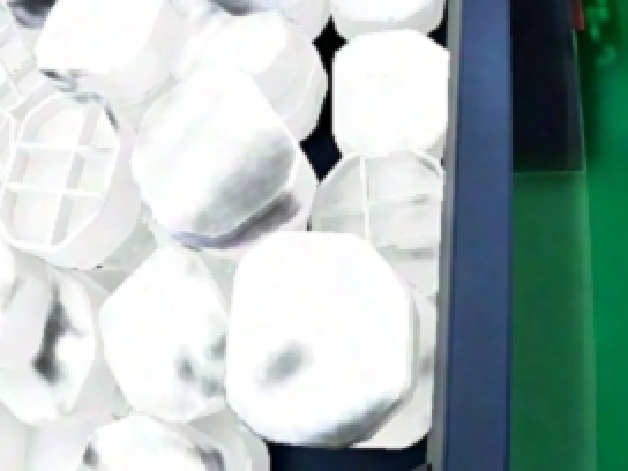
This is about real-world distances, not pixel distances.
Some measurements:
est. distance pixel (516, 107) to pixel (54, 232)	16 centimeters.
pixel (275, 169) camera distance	13 centimeters.
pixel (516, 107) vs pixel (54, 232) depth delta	5 centimeters.
